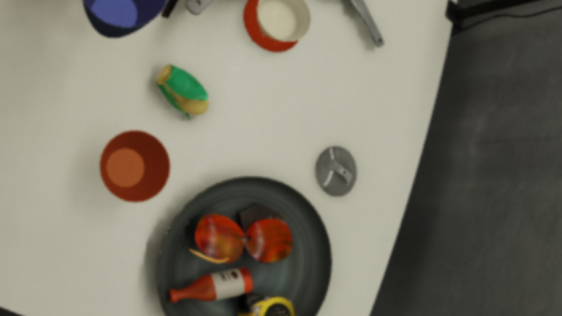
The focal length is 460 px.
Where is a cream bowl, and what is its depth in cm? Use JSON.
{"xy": [287, 8], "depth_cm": 63.5}
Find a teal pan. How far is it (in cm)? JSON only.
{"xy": [363, 12], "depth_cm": 67.9}
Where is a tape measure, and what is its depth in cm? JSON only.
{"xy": [253, 308], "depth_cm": 57.0}
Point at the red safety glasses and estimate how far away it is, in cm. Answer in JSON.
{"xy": [265, 227], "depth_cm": 60.0}
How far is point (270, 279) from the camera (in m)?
0.625
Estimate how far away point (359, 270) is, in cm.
69.9
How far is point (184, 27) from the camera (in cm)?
58.6
